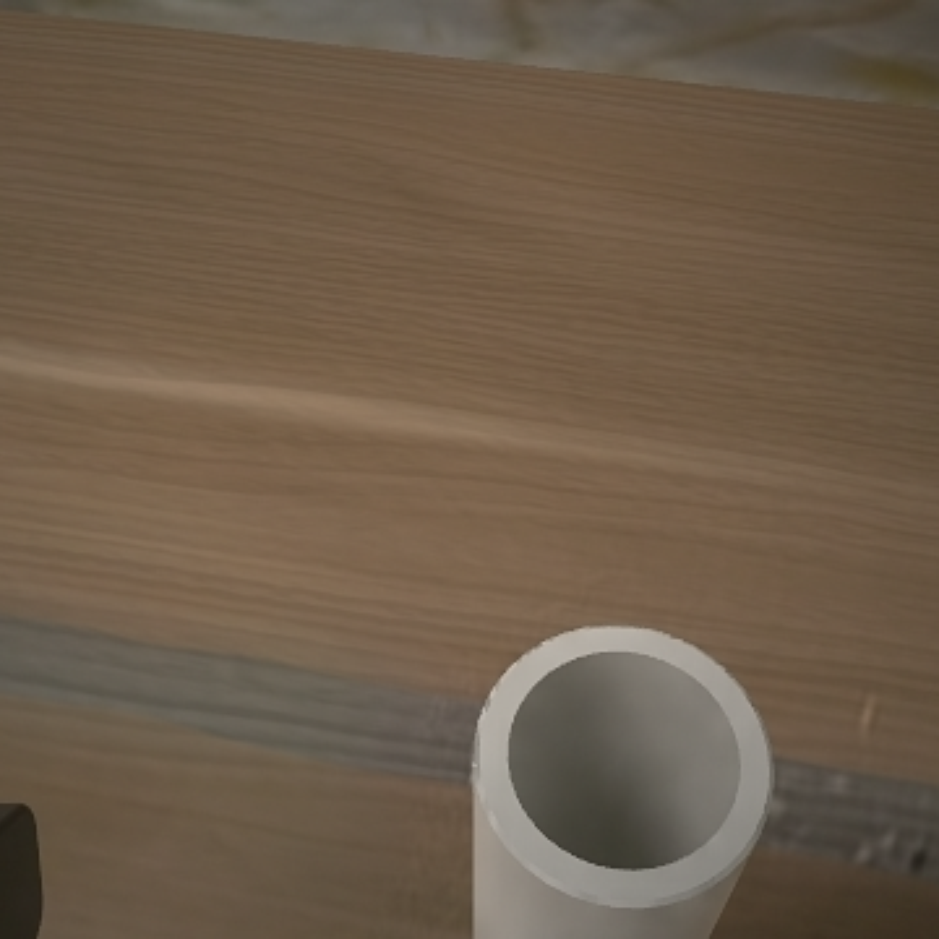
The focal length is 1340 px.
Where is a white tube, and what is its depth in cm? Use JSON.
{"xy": [601, 718], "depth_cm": 13.5}
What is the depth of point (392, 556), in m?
0.36
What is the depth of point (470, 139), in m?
0.46
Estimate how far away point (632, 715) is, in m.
0.13
